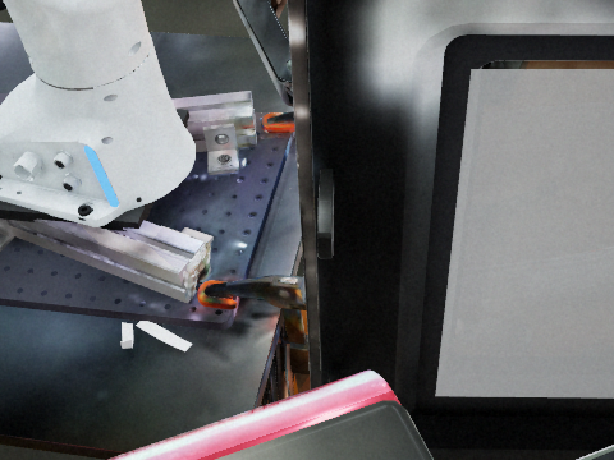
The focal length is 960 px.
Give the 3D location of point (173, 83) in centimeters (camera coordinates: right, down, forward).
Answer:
(-16.4, -18.0, 118.1)

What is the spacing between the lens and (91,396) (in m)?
0.87

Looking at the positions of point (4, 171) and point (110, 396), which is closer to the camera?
point (110, 396)

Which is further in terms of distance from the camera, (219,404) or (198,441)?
(219,404)

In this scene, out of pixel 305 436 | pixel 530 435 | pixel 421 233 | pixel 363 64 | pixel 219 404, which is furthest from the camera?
pixel 219 404

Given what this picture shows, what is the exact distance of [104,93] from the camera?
861 millimetres

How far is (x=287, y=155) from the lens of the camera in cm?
107.1

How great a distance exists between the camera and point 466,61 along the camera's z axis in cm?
26.9

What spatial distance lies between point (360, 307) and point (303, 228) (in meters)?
0.04

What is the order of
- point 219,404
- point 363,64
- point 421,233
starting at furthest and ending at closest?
point 219,404, point 421,233, point 363,64

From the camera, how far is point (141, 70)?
2.864ft

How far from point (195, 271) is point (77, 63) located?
22.1 centimetres

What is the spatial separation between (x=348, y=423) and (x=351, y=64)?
0.14m

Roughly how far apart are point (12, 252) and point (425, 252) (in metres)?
0.75

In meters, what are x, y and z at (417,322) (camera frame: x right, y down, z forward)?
(0.040, 0.034, 0.346)

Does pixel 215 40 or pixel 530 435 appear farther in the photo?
pixel 215 40

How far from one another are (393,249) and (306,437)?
181mm

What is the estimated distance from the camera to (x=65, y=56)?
2.716ft

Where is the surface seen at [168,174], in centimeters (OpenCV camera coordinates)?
(-13.6, -5.5, 94.5)

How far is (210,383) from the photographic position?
87.1cm

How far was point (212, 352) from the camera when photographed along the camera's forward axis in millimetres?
896

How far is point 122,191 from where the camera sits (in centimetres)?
92.4

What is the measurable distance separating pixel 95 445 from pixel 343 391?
74.2 cm
